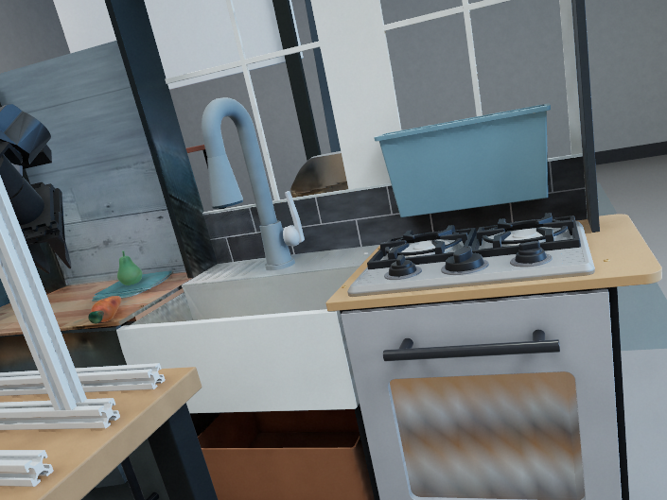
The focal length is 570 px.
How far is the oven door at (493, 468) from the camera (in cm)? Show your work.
Actual size ≈ 31.5 cm
Edges: (374, 476), (619, 460)
Size in the image = sqrt((619 - 374)^2 + (476 - 460)^2) = 246 px
Depth = focal length * actual size / size in the image = 570 * 31.5 / 246 = 73.0 cm
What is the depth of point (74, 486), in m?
0.45
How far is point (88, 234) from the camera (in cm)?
108.5
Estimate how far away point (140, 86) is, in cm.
90.3
